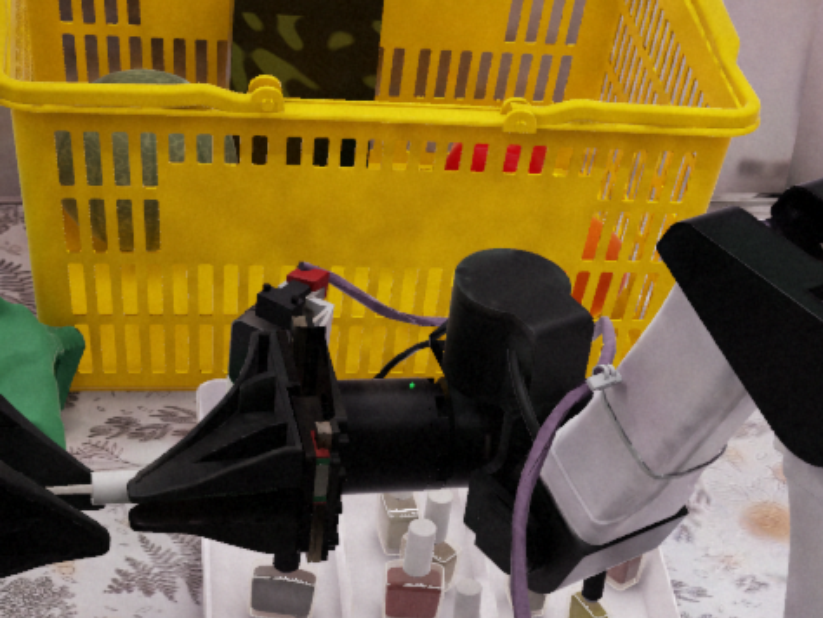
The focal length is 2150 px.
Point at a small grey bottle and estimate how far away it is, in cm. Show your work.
Location: (278, 603)
Edge pixels: (248, 585), (317, 594)
Size in pixels = √((317 - 248)² + (594 - 585)²) = 70 px
Real size ≈ 3.9 cm
Depth = focal length · real size / size in pixels = 2150 · 3.9 / 70 = 119.8 cm
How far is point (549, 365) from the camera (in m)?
1.024
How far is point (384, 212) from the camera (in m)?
1.306
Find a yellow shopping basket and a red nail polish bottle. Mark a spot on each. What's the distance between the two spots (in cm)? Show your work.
Yellow shopping basket: pixel (257, 233), depth ≈ 129.6 cm
Red nail polish bottle: pixel (412, 598), depth ≈ 121.6 cm
Difference across the image ≈ 23.6 cm
Depth difference = 129.6 - 121.6 = 8.0 cm
Straight-line distance = √(difference across the image² + depth difference²) = √(23.6² + 8.0²) = 24.9 cm
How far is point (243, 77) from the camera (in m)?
1.476
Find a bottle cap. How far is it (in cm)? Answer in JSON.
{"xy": [110, 493], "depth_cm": 100.5}
